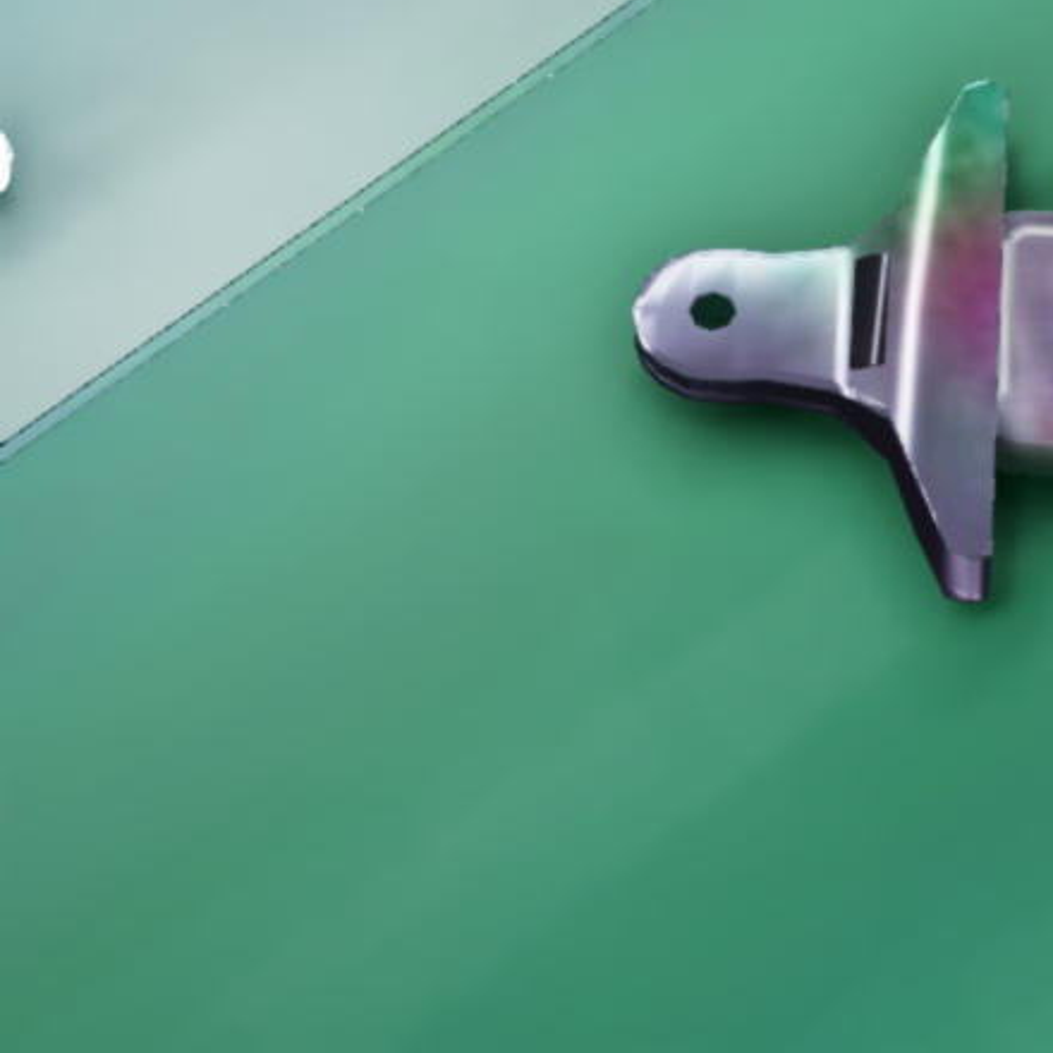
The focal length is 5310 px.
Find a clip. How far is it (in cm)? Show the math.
Pixel: (920, 276)
Opposite edges: (636, 329), (1000, 342)
Size in the image = √((1000 - 636)² + (342 - 329)²) = 364 px
Physical size ≈ 4.8 cm
Depth = focal length · physical size / size in the image = 5310 · 4.8 / 364 = 70.0 cm
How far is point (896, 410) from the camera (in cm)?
68.3
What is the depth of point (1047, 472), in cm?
68.9
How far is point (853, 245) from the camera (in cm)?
69.9
